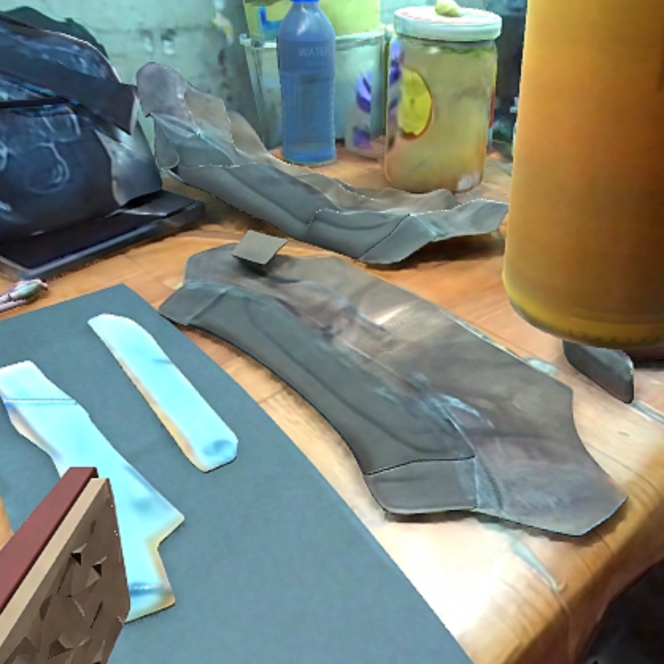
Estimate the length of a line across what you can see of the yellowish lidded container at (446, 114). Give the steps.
Real size ~ 10.2 cm
Endpoints: (386, 110), (488, 118)
Size in pixels = sqrt((488 - 386)**2 + (118 - 110)**2) = 102 px
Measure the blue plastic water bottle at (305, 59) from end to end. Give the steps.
Real size ~ 16.5 cm
Endpoints: (305, 1), (307, 165)
Size in pixels = sqrt((307 - 305)**2 + (165 - 1)**2) = 164 px
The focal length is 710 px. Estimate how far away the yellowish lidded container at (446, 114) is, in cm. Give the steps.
Distance from the camera = focal length * real size / size in pixels = 710 * 10.2 / 102 = 71.0 cm
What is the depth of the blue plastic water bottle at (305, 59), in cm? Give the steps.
Distance from the camera = focal length * real size / size in pixels = 710 * 16.5 / 164 = 71.4 cm
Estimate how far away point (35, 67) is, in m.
0.593
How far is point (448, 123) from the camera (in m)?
0.670
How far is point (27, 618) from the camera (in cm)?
7.1
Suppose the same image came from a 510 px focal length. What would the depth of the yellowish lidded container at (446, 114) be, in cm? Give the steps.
Distance from the camera = focal length * real size / size in pixels = 510 * 10.2 / 102 = 51.0 cm
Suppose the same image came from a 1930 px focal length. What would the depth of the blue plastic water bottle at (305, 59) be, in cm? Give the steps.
Distance from the camera = focal length * real size / size in pixels = 1930 * 16.5 / 164 = 194.2 cm
